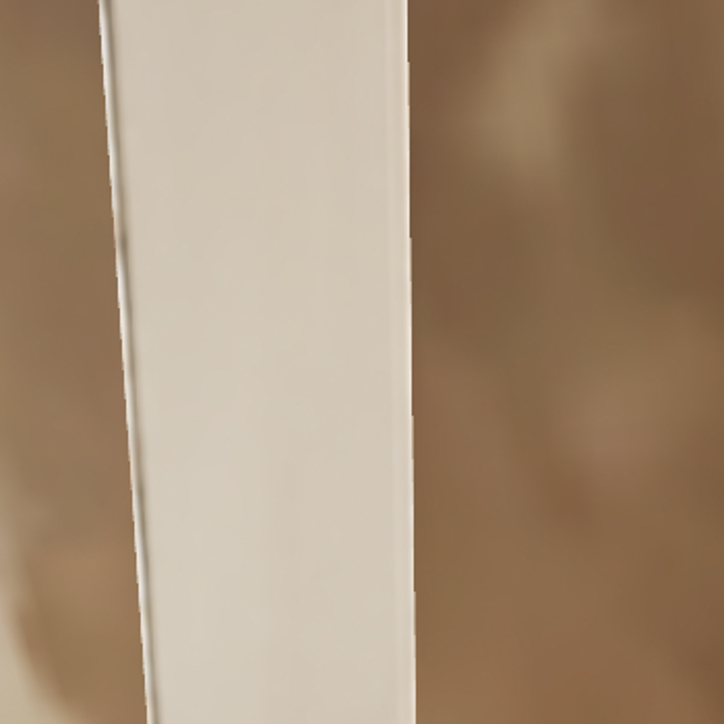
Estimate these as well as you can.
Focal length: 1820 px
how far is it the spot at pixel <152, 509> to the spot at pixel <325, 679>
(in cm)
1.1
What's the range from the camera to the spot at pixel <325, 679>, in cm?
8.3
Could you estimate how far the spot at pixel <398, 499> is from the camera, in cm?
8.0
Tell me the distance from the viewpoint to the spot at pixel <226, 584>. (in cm)
8.1
What is the depth value of the spot at pixel <249, 652>, in cm?
8.2
Straight-line distance, the spot at pixel <156, 247> to the spot at pixel <290, 272>, in cm?
0.6
what depth is the spot at pixel <152, 509> at
(in cm)
8.0
